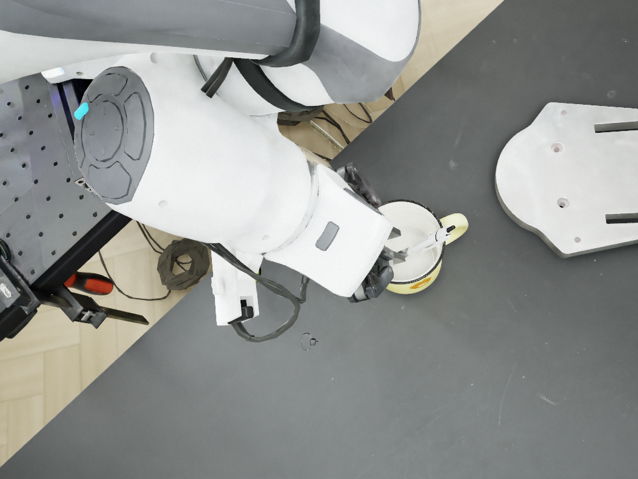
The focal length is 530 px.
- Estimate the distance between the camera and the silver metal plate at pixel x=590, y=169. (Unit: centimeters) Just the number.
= 61.7
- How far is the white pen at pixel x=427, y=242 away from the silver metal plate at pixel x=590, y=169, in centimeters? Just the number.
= 22.1
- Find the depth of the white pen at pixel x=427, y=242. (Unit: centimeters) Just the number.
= 56.9
